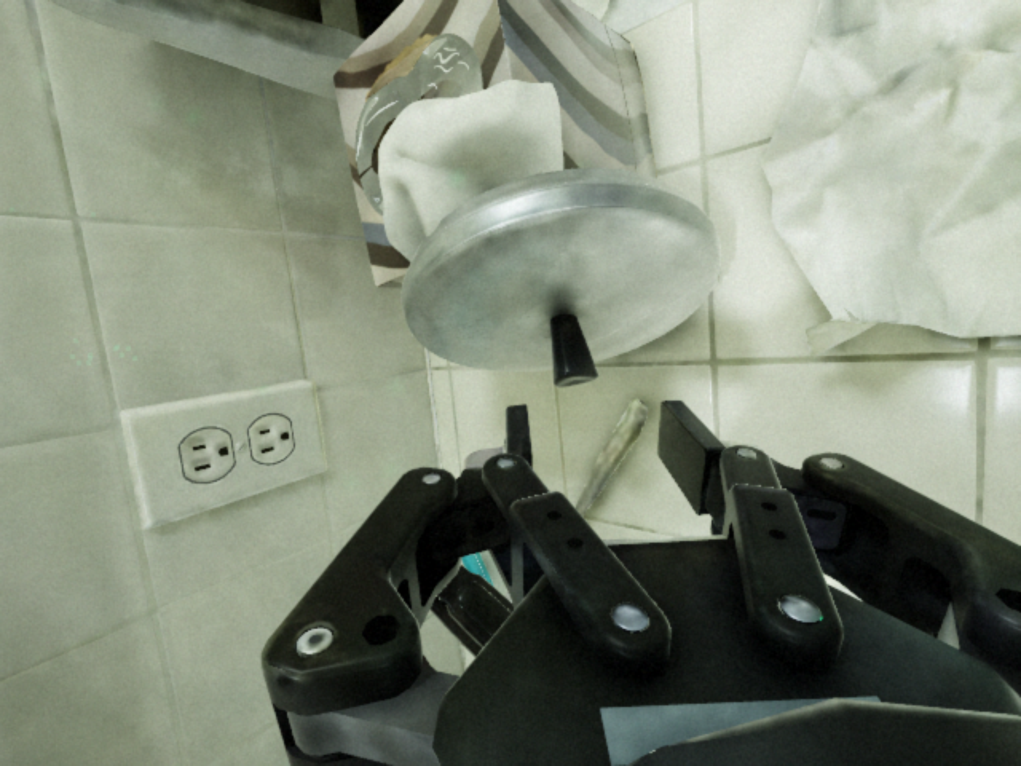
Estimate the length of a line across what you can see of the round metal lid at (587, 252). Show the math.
Actual span ≈ 14.3 cm
Opposite edges: (434, 354), (681, 191)
Span in pixels = √((681 - 434)² + (354 - 191)²) = 296 px
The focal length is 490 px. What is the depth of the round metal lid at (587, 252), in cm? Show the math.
Distance from the camera = focal length × actual span / span in pixels = 490 × 14.3 / 296 = 23.7 cm
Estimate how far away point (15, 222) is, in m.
0.240
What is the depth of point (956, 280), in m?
0.205
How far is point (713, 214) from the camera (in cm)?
26.8
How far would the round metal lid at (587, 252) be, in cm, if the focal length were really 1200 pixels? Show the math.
Distance from the camera = focal length × actual span / span in pixels = 1200 × 14.3 / 296 = 58.0 cm
